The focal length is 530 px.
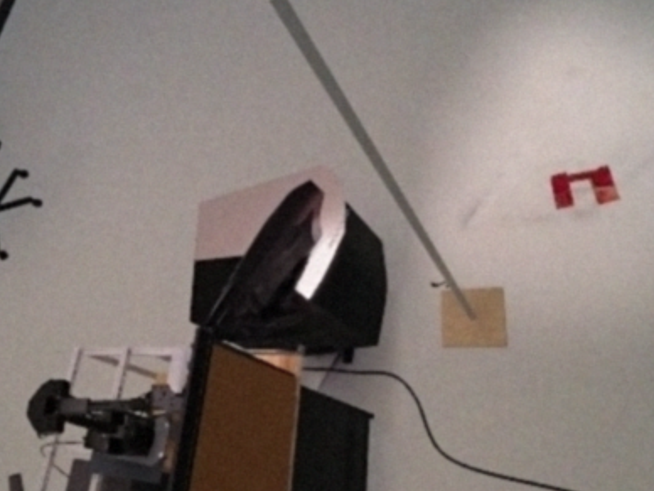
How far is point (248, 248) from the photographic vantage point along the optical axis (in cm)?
150.9

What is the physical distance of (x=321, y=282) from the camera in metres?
1.443

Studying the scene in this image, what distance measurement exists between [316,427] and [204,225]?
0.707 metres

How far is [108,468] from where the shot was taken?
1.318 m

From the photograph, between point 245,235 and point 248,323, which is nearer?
point 248,323

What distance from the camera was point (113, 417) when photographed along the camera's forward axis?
1220 millimetres

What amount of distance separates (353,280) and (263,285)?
323 mm

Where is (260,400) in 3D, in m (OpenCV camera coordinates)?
(-0.136, 0.320, 1.085)

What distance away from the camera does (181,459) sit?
0.841 meters

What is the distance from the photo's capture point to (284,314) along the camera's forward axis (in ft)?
4.659

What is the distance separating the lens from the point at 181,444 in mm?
844

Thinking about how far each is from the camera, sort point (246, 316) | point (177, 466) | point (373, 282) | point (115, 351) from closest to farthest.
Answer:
1. point (177, 466)
2. point (246, 316)
3. point (115, 351)
4. point (373, 282)

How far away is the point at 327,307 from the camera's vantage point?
147.9 cm

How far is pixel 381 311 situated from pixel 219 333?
22.91 inches

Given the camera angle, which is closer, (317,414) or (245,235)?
(317,414)

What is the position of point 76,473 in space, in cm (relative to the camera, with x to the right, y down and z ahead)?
(-72.9, 67.1, 146.7)

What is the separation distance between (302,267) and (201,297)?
0.338 m

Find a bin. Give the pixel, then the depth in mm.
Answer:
(337, 274), 1528 mm
